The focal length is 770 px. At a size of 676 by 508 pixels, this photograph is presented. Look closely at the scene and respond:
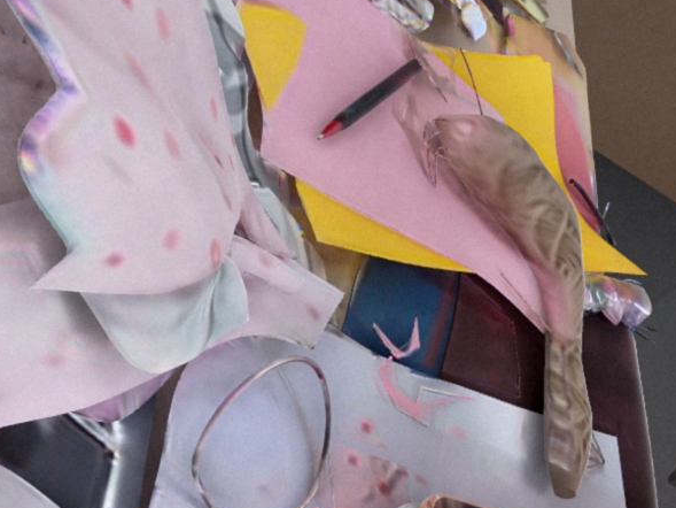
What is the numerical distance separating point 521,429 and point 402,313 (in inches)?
3.90

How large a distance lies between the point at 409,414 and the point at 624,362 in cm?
20.4

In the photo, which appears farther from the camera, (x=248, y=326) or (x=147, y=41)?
(x=248, y=326)

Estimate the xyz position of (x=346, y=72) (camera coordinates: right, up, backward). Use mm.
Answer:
(6, 126, -533)

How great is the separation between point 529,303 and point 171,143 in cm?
31.5

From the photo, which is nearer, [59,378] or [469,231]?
[59,378]

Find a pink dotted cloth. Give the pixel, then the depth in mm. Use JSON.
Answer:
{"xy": [134, 147], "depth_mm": 227}

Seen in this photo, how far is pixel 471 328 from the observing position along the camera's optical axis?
0.485 meters

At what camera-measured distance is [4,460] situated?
317mm

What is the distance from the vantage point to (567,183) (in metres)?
0.685

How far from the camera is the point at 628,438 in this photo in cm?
50.4

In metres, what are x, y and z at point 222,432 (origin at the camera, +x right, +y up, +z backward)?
(-0.052, -0.081, -0.348)

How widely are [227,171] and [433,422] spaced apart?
0.660 ft

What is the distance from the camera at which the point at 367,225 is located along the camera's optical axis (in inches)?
17.59

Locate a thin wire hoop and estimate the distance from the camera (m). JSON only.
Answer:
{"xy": [321, 467], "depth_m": 0.362}

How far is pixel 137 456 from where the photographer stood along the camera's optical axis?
33.7cm

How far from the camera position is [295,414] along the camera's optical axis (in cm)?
37.4

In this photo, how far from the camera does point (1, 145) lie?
24.3 centimetres

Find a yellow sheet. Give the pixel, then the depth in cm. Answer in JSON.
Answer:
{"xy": [274, 40], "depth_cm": 50.8}
